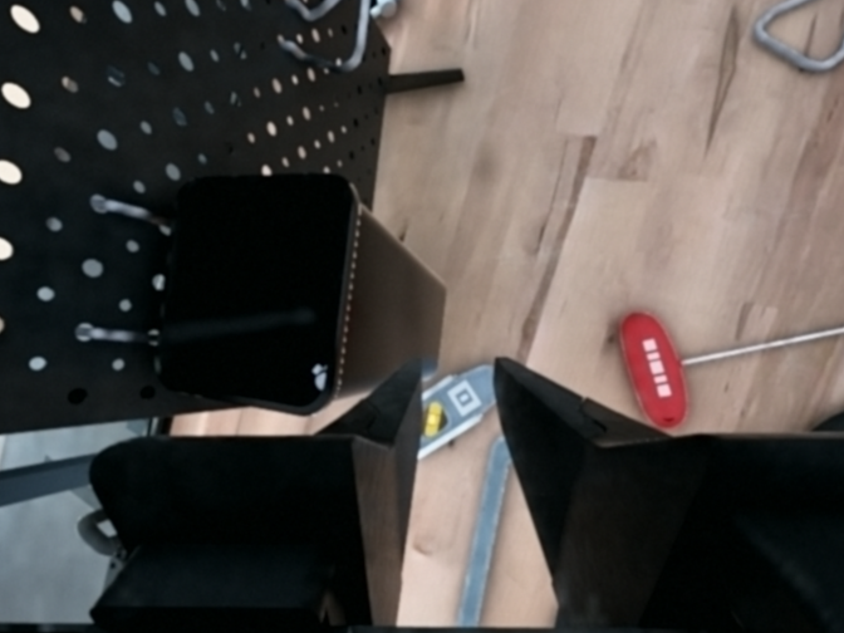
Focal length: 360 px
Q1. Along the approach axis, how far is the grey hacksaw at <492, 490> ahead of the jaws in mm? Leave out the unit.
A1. 107

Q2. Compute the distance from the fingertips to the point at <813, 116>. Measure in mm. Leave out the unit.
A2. 303

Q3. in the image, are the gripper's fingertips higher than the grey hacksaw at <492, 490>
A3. yes

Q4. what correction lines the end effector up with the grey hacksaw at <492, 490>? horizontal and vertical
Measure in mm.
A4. 46 right / 162 down

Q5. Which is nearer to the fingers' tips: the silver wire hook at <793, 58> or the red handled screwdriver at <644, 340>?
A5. red handled screwdriver

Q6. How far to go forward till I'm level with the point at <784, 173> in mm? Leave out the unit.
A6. 162

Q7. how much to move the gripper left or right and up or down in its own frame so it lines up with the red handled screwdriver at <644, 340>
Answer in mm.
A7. 138 right / 44 down

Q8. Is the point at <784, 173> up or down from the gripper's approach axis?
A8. up

